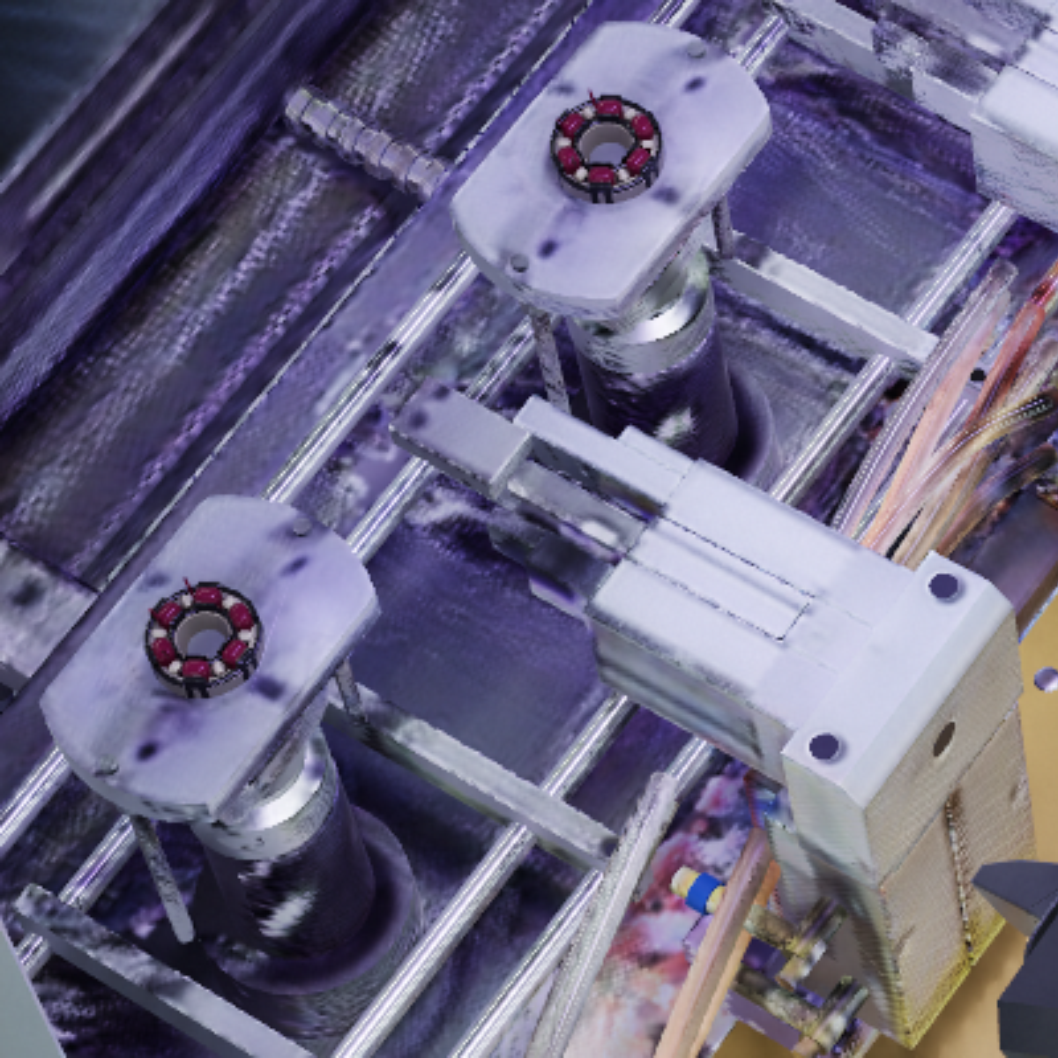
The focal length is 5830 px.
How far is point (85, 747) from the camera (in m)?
1.306
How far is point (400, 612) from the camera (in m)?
1.492
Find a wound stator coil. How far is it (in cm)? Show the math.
Location: (244, 636)
Opposite edges: (160, 682), (245, 596)
Apparent size = sqrt((245 - 160)^2 + (682 - 596)^2) = 121 px
Physical size: about 2.8 cm
Depth = focal length * physical size / apparent size = 5830 * 2.8 / 121 = 134.9 cm
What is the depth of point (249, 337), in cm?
174.7
